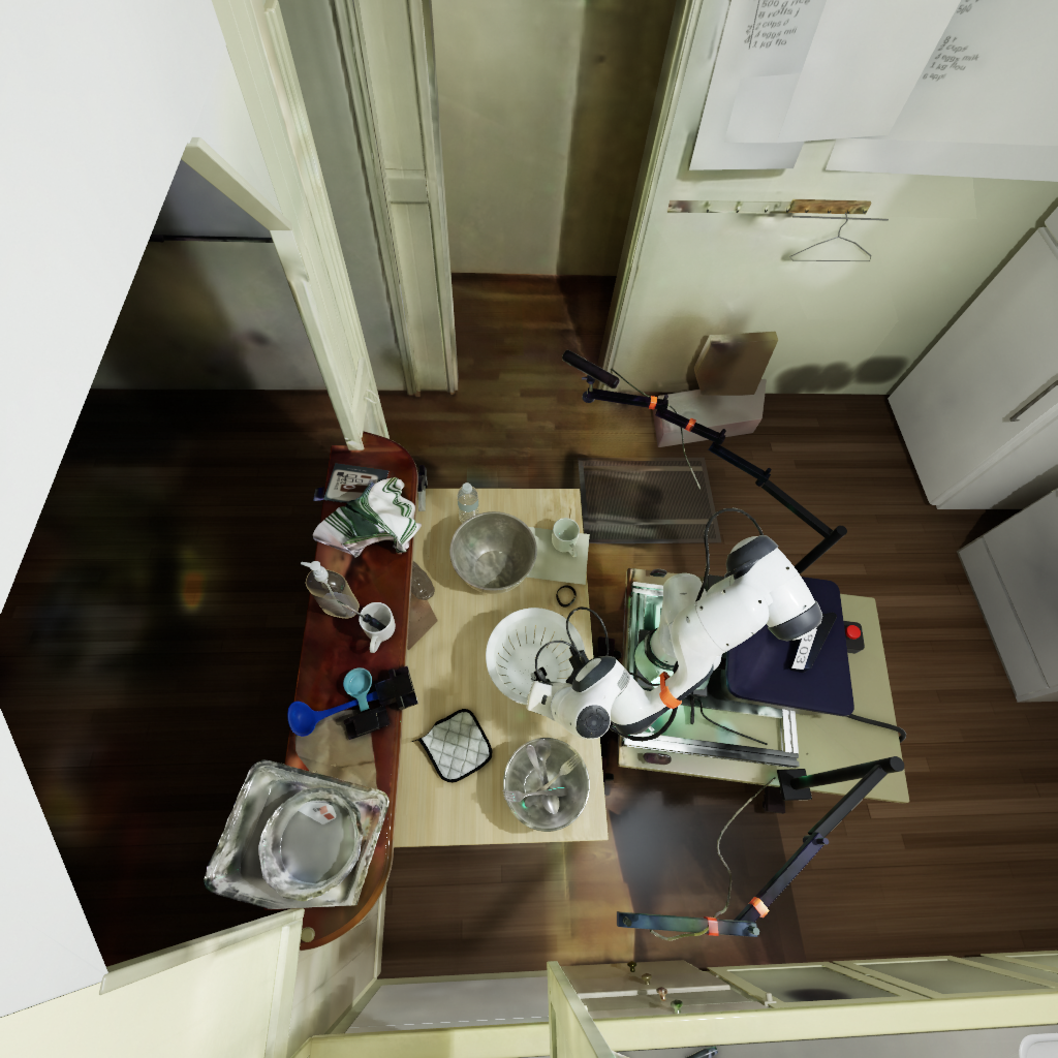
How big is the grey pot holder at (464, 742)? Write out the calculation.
Real size: about 16.7 cm
Edges: (437, 721), (476, 770)
Apparent size = sqrt((476 - 437)^2 + (770 - 721)^2) = 63 px
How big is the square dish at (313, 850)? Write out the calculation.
Real size: about 32.5 cm
Edges: (226, 821), (369, 862)
Apparent size = sqrt((369 - 226)^2 + (862 - 821)^2) = 149 px
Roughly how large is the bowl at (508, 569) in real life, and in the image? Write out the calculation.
Real size: about 25.2 cm
Edges: (464, 580), (523, 521)
Apparent size = sqrt((523 - 464)^2 + (580 - 521)^2) = 83 px
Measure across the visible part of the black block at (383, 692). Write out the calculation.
Real size: about 12.3 cm
Edges: (365, 698), (413, 684)
Apparent size = sqrt((413 - 365)^2 + (698 - 684)^2) = 50 px
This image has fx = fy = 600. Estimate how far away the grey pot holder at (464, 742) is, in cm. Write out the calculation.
Distance from the camera = focal length * real size / apparent size = 600 * 16.7 / 63 = 159.0 cm
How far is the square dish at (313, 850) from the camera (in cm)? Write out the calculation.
Distance from the camera = focal length * real size / apparent size = 600 * 32.5 / 149 = 130.9 cm
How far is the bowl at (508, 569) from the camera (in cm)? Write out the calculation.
Distance from the camera = focal length * real size / apparent size = 600 * 25.2 / 83 = 182.2 cm
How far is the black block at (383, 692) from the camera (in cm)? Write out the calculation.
Distance from the camera = focal length * real size / apparent size = 600 * 12.3 / 50 = 147.6 cm
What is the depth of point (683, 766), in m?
1.693
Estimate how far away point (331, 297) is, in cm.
155.0
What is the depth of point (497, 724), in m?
1.655
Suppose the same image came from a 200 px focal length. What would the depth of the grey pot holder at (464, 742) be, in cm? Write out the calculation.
Distance from the camera = focal length * real size / apparent size = 200 * 16.7 / 63 = 53.0 cm
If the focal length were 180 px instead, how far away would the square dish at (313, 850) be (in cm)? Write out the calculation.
Distance from the camera = focal length * real size / apparent size = 180 * 32.5 / 149 = 39.3 cm
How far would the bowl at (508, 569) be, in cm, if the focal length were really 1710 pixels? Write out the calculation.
Distance from the camera = focal length * real size / apparent size = 1710 * 25.2 / 83 = 519.2 cm
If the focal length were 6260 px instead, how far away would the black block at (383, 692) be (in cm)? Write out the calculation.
Distance from the camera = focal length * real size / apparent size = 6260 * 12.3 / 50 = 1540.0 cm
